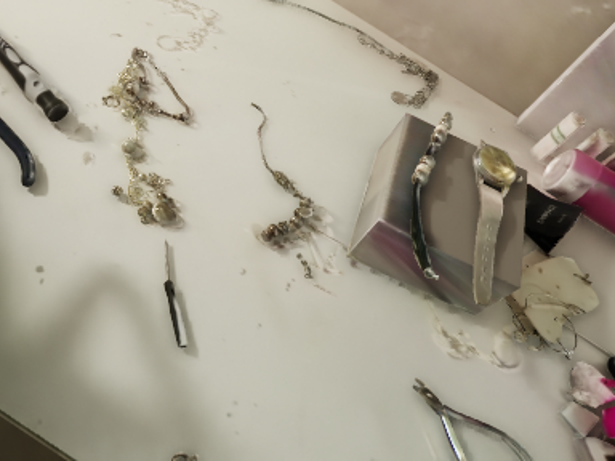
From this vantage point, how far off is the pink bottle at (x=588, y=192), in cm?

It's about 54.2 centimeters away.

Find the distance between the beaded charm bracelet at (x=420, y=247) and the camera. Answer in cm.

That's 40.0 centimeters.

How far does the camera sit from the small black box at (x=542, y=228), in cm?

52.7 centimeters from the camera.

closer one? pixel (x=569, y=207) / the wristwatch at (x=497, y=164)

The wristwatch at (x=497, y=164) is the nearer one.

what depth is the silver chain necklace at (x=426, y=72) at
Answer in cm.

60.4 centimeters from the camera.

Which one is more in the foreground, pixel (x=543, y=197) or pixel (x=277, y=181)?

Pixel (x=277, y=181) is closer to the camera.

Depth check: which is nearer the camera, pixel (x=601, y=132) or pixel (x=394, y=253)?

Pixel (x=394, y=253) is the nearer one.

